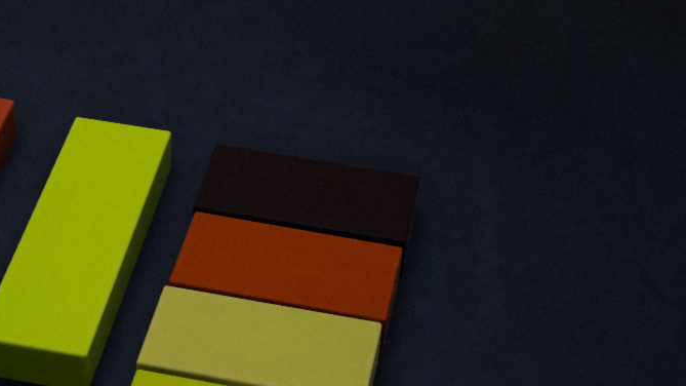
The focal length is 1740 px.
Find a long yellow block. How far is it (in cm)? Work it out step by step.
Location: (110, 185)
Edges: (23, 233), (132, 273)
Size in the image = √((132 - 23)² + (273 - 233)²) = 116 px
Physical size ≈ 3.1 cm
Distance = focal length × physical size / size in the image = 1740 × 3.1 / 116 = 46.5 cm
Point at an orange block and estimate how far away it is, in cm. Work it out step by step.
Location: (226, 262)
Edges: (186, 234), (393, 303)
Size in the image = √((393 - 186)² + (303 - 234)²) = 218 px
Physical size ≈ 5.9 cm
Distance = focal length × physical size / size in the image = 1740 × 5.9 / 218 = 47.1 cm
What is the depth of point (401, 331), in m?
0.46
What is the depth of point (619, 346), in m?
0.46
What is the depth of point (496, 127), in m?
0.53
